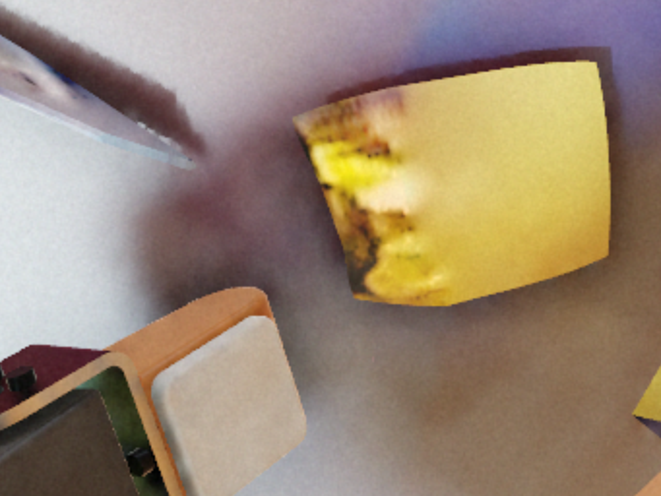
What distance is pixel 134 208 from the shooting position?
0.20 meters

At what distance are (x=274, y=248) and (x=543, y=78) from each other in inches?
2.13

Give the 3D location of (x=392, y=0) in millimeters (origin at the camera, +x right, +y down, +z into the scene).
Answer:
(10, -40, 182)

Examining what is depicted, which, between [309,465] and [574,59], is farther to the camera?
[309,465]

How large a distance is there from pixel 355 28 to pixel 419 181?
2.7cm

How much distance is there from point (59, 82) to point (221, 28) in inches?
1.07

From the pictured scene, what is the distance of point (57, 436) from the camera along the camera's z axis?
0.15 m

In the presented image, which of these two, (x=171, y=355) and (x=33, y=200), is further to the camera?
(x=33, y=200)

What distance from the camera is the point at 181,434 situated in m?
0.17

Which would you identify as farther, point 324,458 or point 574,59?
point 324,458

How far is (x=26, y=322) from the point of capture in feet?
0.67

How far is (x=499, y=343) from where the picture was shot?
203 mm

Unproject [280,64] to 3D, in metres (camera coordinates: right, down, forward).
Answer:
(-0.008, -0.030, 0.186)

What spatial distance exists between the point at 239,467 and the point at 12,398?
37 mm

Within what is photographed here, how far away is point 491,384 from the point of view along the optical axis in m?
0.21

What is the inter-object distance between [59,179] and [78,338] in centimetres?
2.9

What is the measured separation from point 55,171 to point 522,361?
0.287 feet

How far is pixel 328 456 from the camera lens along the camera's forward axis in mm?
211

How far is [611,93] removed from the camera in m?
0.19

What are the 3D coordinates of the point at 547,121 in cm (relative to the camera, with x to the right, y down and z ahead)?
(3.5, -2.0, 18.2)

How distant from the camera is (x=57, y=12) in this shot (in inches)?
7.24
